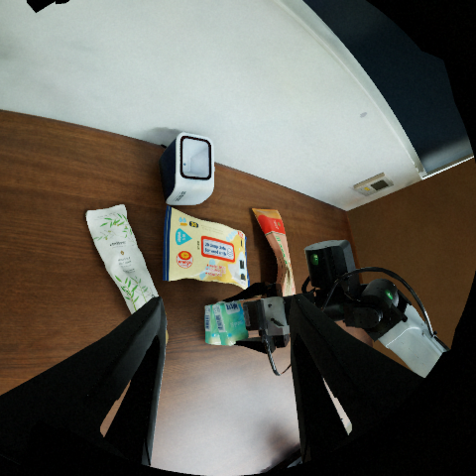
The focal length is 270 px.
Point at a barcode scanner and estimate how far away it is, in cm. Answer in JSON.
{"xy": [193, 187], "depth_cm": 48.7}
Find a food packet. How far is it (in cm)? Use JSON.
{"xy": [269, 218], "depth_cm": 65.3}
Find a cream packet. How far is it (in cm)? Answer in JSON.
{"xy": [221, 260], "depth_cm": 49.9}
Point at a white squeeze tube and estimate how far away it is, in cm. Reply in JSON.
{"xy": [118, 253], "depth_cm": 38.4}
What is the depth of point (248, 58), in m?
0.346
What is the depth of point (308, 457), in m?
0.065
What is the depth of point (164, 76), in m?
0.362
